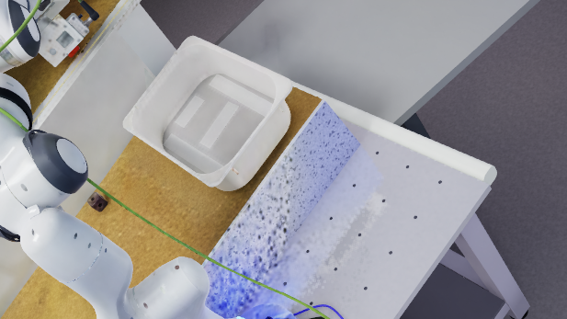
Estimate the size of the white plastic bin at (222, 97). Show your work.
True size ≈ 31.6 cm
Opposite edges: (178, 164), (249, 60)
Size in the image = √((249 − 178)² + (164 − 60)²) = 126 px
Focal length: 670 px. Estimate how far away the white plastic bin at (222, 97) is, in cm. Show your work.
Distance from the camera = focal length × true size ÷ size in the image = 670 × 31.6 ÷ 126 = 168.0 cm
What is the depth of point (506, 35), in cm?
255.7
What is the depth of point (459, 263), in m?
2.07
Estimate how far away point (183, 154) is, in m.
1.68
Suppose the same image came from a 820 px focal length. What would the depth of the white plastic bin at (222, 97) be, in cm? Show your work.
Distance from the camera = focal length × true size ÷ size in the image = 820 × 31.6 ÷ 126 = 205.7 cm
